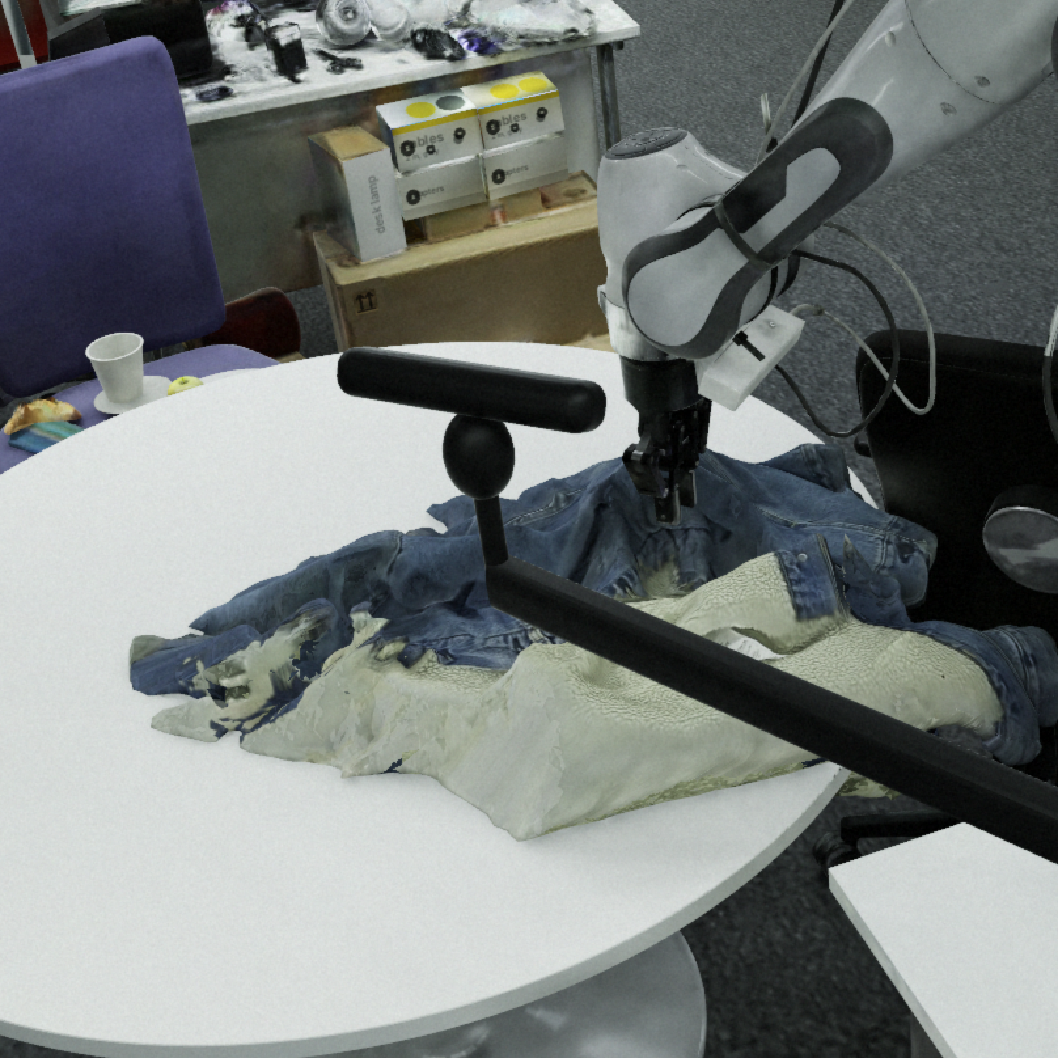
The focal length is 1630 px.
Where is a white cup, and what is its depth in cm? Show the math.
Pixel: (119, 371)
Edge pixels: (115, 334), (115, 402)
Span in the image = 402 − 334 = 68 px
True span ≈ 11.1 cm
Distance = focal length × true span / span in the image = 1630 × 11.1 / 68 = 266.1 cm
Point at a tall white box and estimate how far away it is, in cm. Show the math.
Pixel: (358, 194)
Edge pixels: (344, 124), (372, 259)
Span in the image = √((372 − 344)² + (259 − 124)²) = 138 px
True span ≈ 28.8 cm
Distance = focal length × true span / span in the image = 1630 × 28.8 / 138 = 340.2 cm
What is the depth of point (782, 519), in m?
1.705
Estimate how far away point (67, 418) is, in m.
2.584
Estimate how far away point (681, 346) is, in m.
1.228
